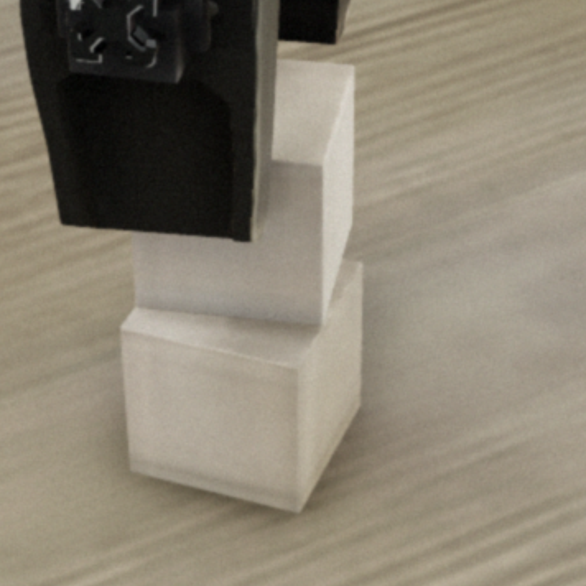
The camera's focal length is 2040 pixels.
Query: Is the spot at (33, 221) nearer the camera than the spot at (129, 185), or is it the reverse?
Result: the spot at (129, 185)
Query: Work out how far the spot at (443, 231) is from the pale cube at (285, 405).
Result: around 85 millimetres
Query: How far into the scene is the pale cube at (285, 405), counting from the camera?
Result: around 298 millimetres
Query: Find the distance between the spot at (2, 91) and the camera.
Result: around 415 millimetres
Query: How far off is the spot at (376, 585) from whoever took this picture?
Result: around 297 millimetres
